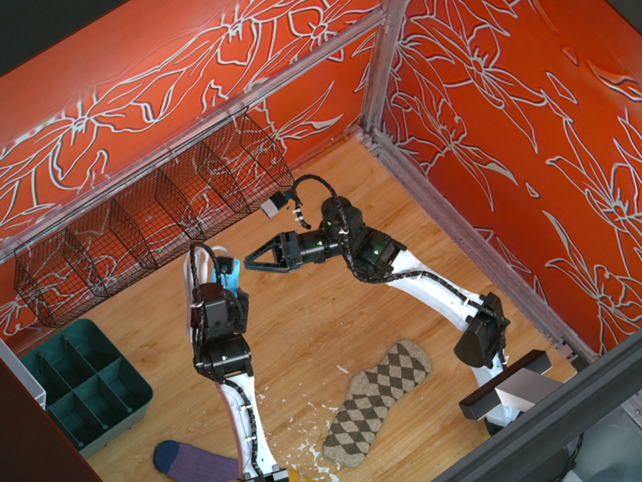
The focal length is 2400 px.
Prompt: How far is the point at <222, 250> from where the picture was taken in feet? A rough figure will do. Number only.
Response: 15

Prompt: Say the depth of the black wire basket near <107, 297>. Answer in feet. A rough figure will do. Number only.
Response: 15

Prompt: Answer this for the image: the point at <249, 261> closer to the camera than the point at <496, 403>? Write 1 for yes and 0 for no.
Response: 0

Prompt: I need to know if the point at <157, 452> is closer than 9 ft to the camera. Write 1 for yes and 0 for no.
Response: 0

